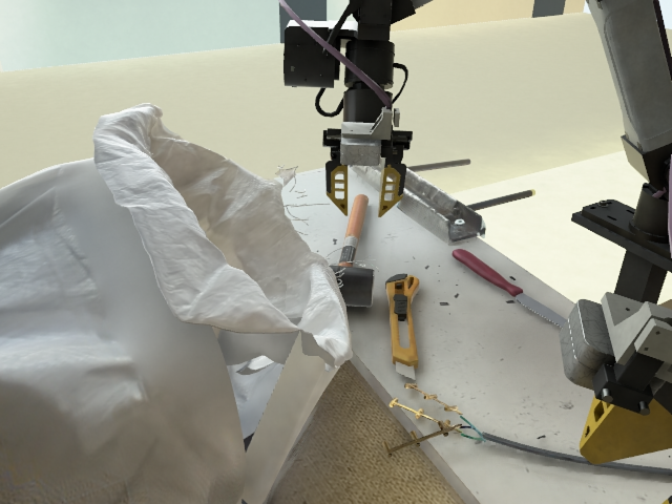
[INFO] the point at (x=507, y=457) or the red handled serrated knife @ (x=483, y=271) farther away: the red handled serrated knife @ (x=483, y=271)
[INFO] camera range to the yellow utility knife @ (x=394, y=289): 27.6 inches
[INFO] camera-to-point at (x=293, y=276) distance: 25.4 inches
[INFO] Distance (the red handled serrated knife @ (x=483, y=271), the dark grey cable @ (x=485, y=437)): 10.5 inches
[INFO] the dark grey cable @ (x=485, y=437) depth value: 20.3 inches
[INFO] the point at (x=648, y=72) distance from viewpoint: 27.9 inches
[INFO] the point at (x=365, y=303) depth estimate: 26.5 inches
